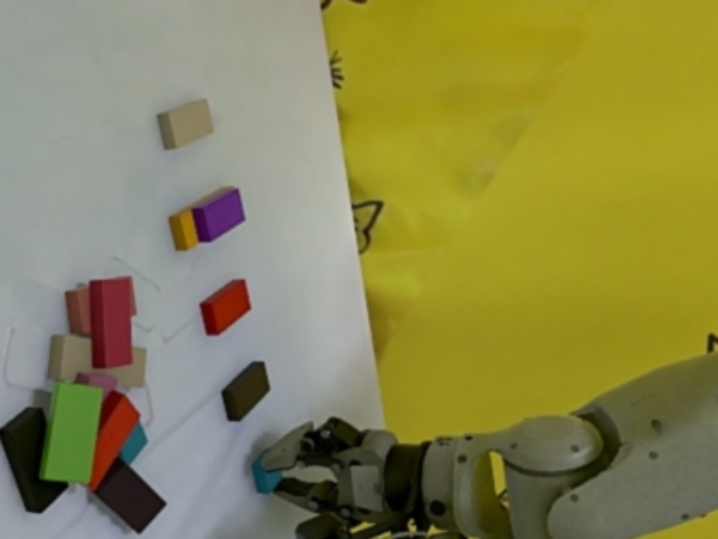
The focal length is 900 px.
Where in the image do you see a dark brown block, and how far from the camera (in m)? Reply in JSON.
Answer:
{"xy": [239, 403], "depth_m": 0.762}

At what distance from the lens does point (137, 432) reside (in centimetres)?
63.1

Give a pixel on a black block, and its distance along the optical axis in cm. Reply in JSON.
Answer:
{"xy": [16, 435], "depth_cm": 52.3}

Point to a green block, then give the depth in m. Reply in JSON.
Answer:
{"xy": [77, 437], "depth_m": 0.544}

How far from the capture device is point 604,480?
65.4 centimetres

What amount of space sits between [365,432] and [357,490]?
49 mm

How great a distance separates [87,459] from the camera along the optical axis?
545 millimetres

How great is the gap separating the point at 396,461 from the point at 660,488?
198 mm

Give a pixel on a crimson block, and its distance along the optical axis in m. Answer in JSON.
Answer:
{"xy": [111, 333], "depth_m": 0.588}

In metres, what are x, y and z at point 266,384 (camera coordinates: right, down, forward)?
(-0.084, 0.104, 0.806)

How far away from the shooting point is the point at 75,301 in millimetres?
580

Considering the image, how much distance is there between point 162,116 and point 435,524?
0.386 metres

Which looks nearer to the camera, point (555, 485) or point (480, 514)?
point (555, 485)

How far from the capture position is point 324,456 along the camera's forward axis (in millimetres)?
759

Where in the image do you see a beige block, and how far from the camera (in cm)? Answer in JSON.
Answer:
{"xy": [188, 121], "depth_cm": 70.4}

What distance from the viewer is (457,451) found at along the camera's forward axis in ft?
2.349

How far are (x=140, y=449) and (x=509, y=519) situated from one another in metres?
0.306

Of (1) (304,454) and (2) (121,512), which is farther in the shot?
(1) (304,454)

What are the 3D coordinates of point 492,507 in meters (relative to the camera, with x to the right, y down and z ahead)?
(0.105, 0.193, 0.751)

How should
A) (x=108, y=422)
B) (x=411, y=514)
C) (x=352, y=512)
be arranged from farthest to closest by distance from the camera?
1. (x=352, y=512)
2. (x=411, y=514)
3. (x=108, y=422)

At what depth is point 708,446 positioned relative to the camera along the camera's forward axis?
64.7 cm

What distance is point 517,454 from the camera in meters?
0.682
